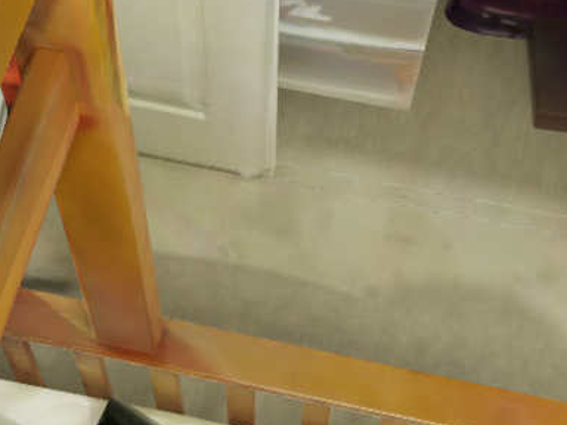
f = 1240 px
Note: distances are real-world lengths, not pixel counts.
distance between the spot at pixel (x=231, y=238) and the spot at pixel (x=267, y=205): 0.4 feet
the spot at pixel (x=267, y=205) camera range: 8.7 feet
the spot at pixel (x=15, y=185) depth: 3.0 feet
viewer distance to the spot at pixel (x=479, y=191): 8.8 feet
distance from the spot at pixel (x=526, y=140) to the spot at pixel (x=532, y=186): 0.4 feet
real distance the spot at pixel (x=479, y=191) to the spot at pixel (x=15, y=185): 6.1 feet
depth at the spot at pixel (x=551, y=143): 9.0 feet
the spot at pixel (x=231, y=238) camera range: 8.6 feet
